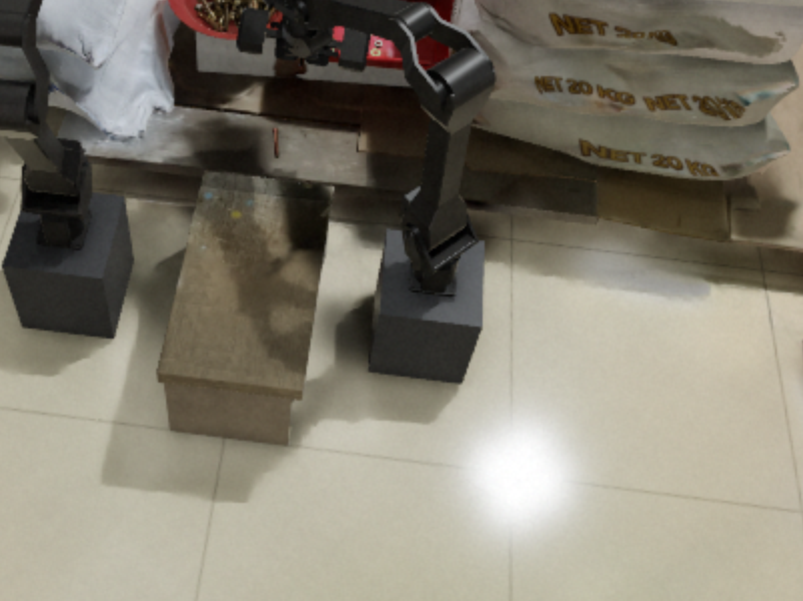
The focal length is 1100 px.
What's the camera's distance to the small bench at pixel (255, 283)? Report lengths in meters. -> around 1.49 m
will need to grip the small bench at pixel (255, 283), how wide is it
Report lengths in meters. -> around 0.19 m
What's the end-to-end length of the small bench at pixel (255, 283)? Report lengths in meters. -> around 0.37 m
